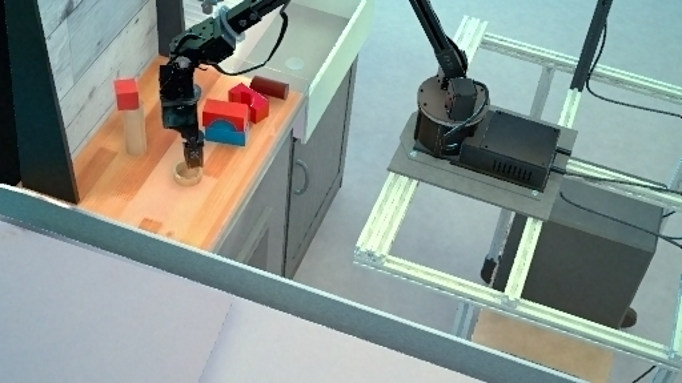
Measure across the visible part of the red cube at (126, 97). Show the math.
Actual span ≈ 3.9 cm
Opposite edges: (125, 79), (128, 108)
Apparent span = √((128 − 125)² + (108 − 79)²) = 29 px
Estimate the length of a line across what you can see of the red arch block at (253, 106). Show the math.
Actual span ≈ 6.7 cm
Opposite edges: (233, 87), (266, 117)
Apparent span = √((266 − 233)² + (117 − 87)²) = 45 px
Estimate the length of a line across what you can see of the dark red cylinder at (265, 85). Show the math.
Actual span ≈ 6.0 cm
Opposite edges: (250, 82), (288, 92)
Apparent span = √((288 − 250)² + (92 − 82)²) = 39 px
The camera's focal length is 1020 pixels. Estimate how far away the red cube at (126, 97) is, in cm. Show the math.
Distance from the camera = focal length × actual span ÷ apparent span = 1020 × 3.9 ÷ 29 = 137.2 cm
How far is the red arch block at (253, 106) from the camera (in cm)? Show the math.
Distance from the camera = focal length × actual span ÷ apparent span = 1020 × 6.7 ÷ 45 = 151.9 cm
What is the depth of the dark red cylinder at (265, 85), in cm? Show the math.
Distance from the camera = focal length × actual span ÷ apparent span = 1020 × 6.0 ÷ 39 = 156.9 cm
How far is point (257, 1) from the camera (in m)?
1.229
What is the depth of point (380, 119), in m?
2.373
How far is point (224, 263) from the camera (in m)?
1.113
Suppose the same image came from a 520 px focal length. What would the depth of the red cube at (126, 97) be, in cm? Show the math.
Distance from the camera = focal length × actual span ÷ apparent span = 520 × 3.9 ÷ 29 = 69.9 cm
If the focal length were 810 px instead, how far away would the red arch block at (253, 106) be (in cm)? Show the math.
Distance from the camera = focal length × actual span ÷ apparent span = 810 × 6.7 ÷ 45 = 120.6 cm
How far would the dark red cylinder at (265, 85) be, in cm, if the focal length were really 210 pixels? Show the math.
Distance from the camera = focal length × actual span ÷ apparent span = 210 × 6.0 ÷ 39 = 32.3 cm
